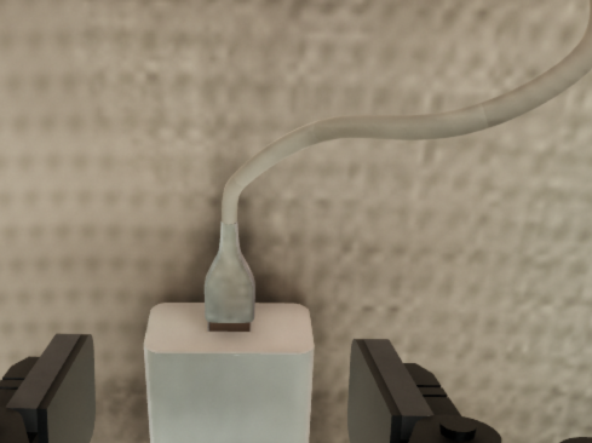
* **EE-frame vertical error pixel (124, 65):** Up 6.3 cm.
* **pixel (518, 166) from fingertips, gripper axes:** Right 8.4 cm, then up 3.5 cm, then forward 7.7 cm.
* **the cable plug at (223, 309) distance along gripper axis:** 6.9 cm.
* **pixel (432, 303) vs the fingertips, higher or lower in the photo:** Higher.
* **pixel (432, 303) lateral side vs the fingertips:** Right.
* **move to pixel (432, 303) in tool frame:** Right 6.5 cm, then down 1.0 cm, then forward 8.8 cm.
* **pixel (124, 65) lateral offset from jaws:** Left 2.8 cm.
